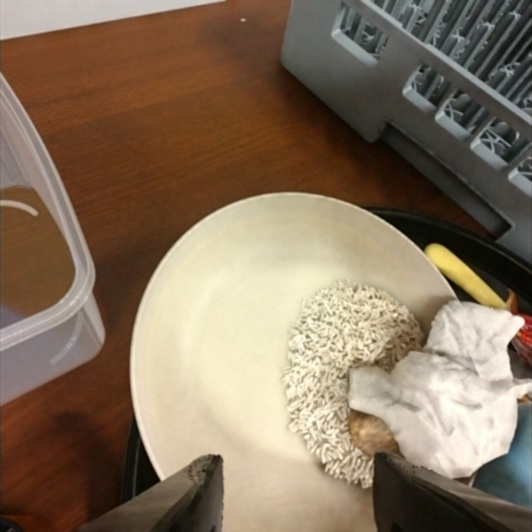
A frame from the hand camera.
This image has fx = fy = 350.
* **side shift to align with the white crumpled tissue:** Right 8.2 cm
* **forward distance from the fingertips along the gripper's axis to the white crumpled tissue:** 10.6 cm
* **measured depth of the surface at (x=470, y=125):** 34.3 cm
